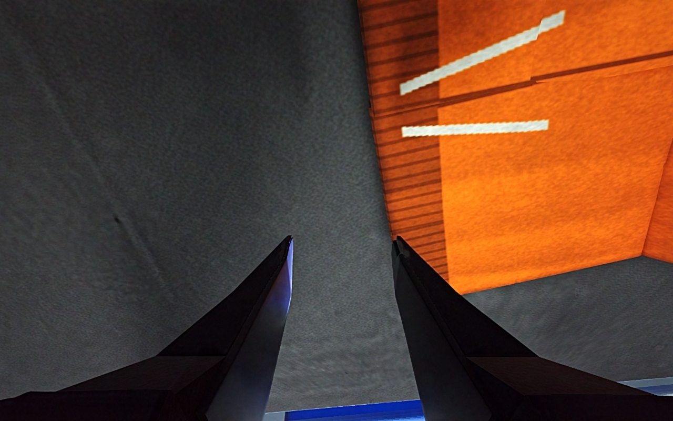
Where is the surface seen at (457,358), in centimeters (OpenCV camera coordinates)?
(2.6, 3.2, 6.9)

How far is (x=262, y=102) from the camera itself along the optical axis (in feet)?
0.506

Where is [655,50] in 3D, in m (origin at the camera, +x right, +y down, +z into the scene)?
(0.140, -0.070, 0.140)

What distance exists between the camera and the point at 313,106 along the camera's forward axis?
0.156m

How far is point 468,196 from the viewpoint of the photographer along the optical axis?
180mm

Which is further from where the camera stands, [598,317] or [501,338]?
[598,317]

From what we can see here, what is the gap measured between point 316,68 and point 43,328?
0.273m

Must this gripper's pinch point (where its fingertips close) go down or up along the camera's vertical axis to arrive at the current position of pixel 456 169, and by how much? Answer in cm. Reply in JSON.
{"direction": "up", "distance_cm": 3.6}

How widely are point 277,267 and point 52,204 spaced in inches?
6.46

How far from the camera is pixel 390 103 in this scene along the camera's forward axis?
5.93 inches

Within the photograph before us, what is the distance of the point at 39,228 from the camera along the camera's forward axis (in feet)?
0.616

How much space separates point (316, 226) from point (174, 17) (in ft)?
0.403

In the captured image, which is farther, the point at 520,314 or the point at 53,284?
the point at 520,314

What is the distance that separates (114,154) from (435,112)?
0.164 m

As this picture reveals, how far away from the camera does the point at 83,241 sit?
19.4cm

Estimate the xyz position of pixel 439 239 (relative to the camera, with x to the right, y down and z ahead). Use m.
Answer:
(0.064, 0.018, 0.197)

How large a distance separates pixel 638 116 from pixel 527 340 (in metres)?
0.192

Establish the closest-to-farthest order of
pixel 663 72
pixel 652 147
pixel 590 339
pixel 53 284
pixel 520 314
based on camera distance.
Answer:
pixel 663 72, pixel 652 147, pixel 53 284, pixel 520 314, pixel 590 339

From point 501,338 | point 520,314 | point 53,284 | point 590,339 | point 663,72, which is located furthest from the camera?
point 590,339

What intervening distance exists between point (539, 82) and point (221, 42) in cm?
14.6

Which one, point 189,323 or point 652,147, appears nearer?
point 652,147

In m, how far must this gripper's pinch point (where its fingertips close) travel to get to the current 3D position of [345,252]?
0.085

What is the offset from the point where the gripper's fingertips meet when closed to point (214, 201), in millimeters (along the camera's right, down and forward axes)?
(-73, -19, 59)

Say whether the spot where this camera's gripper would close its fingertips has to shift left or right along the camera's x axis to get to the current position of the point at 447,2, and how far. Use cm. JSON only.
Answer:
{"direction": "right", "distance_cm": 4.2}

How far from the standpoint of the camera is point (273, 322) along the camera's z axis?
95mm

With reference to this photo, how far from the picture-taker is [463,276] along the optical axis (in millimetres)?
215

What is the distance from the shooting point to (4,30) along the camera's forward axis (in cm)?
13.4
